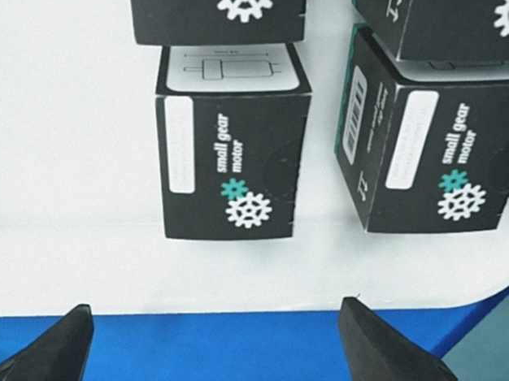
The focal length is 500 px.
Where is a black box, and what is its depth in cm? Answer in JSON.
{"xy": [202, 115], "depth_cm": 14.9}
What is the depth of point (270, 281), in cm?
22.9
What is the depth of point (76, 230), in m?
0.247
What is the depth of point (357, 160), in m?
0.186
